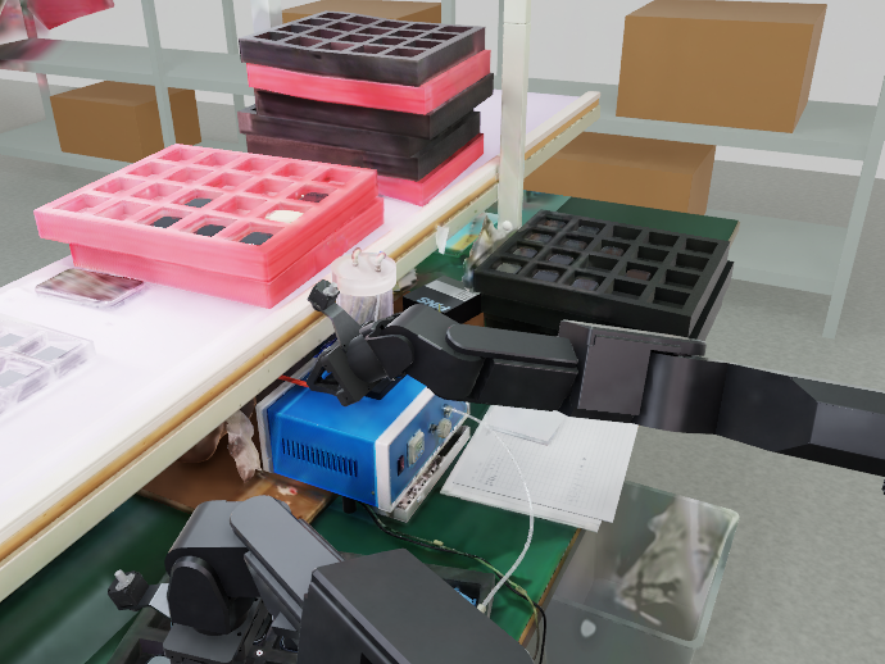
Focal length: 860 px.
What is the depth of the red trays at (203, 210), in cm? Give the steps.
Physical size ≈ 40.0 cm
Opposite edges: (68, 193), (337, 228)
Size in the image = √((337 - 68)² + (228 - 193)²) = 271 px
Distance = focal length × physical size / size in the image = 860 × 40.0 / 271 = 126.9 cm
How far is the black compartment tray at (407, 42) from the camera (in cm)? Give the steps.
Physical size ≈ 37.0 cm
Opposite edges: (247, 35), (469, 58)
Size in the image = √((469 - 247)² + (58 - 35)²) = 223 px
Distance = focal length × physical size / size in the image = 860 × 37.0 / 223 = 142.7 cm
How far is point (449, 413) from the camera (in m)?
1.153
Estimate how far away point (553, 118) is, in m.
1.777
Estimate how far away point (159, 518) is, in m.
1.102
